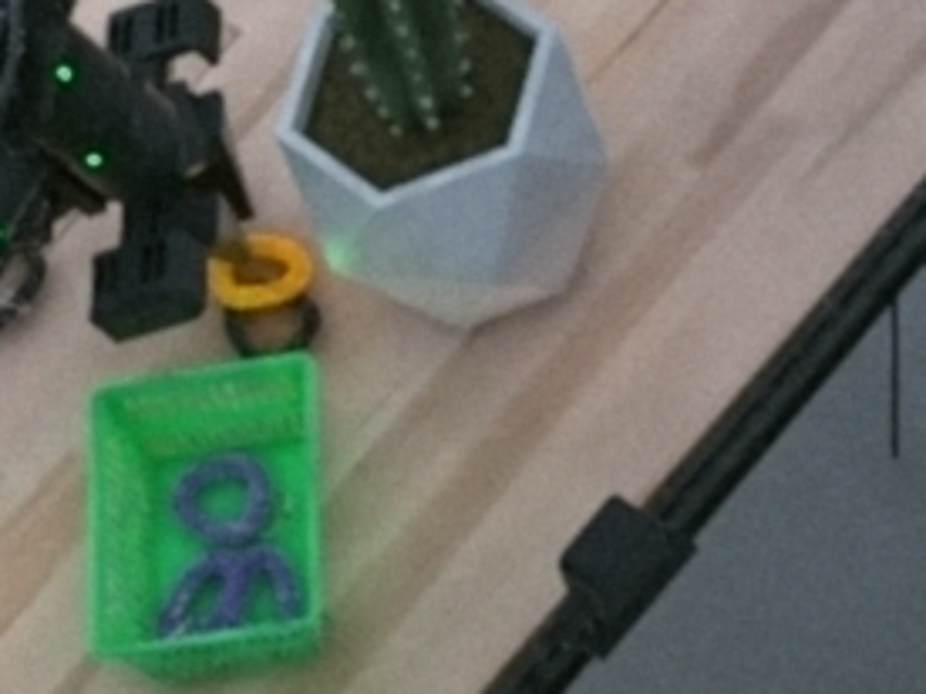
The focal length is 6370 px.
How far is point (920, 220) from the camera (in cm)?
314.5
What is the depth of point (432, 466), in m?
3.163
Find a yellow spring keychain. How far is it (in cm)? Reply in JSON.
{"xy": [277, 247], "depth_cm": 324.6}
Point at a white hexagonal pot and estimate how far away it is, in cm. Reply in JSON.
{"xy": [463, 227], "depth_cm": 308.5}
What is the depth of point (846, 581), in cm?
403.6
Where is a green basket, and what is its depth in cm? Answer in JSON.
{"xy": [223, 651], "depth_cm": 311.1}
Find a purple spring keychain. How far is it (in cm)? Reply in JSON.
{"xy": [203, 469], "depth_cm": 319.1}
